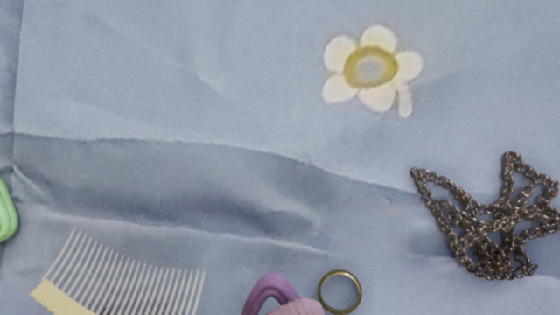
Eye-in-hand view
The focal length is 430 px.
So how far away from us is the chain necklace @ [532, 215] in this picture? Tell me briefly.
It's 8.2 in away.
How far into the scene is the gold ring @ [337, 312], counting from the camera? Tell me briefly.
About 8.7 in from the camera.
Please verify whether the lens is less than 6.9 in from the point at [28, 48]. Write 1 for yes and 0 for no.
0
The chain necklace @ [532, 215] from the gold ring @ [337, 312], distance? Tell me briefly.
approx 4.2 in
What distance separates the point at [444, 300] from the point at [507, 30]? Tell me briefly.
Close to 5.4 in.
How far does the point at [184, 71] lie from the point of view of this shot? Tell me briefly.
8.8 in.
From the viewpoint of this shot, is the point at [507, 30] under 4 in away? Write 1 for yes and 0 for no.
0
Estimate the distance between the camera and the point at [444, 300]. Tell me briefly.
Estimated at 8.7 in.
